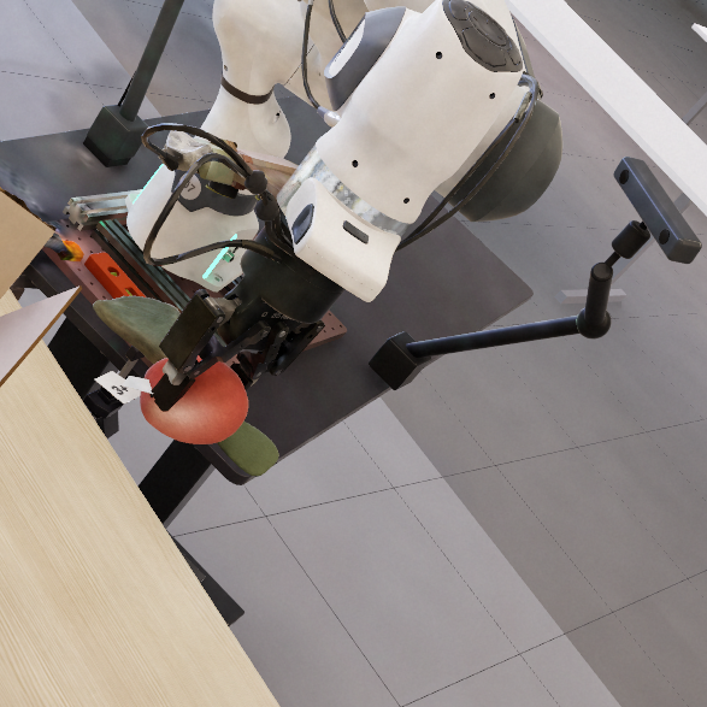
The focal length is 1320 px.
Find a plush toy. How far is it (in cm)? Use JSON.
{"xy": [204, 416], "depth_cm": 99.0}
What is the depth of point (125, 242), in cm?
178.4
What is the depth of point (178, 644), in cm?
140.8
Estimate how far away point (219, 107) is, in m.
1.67
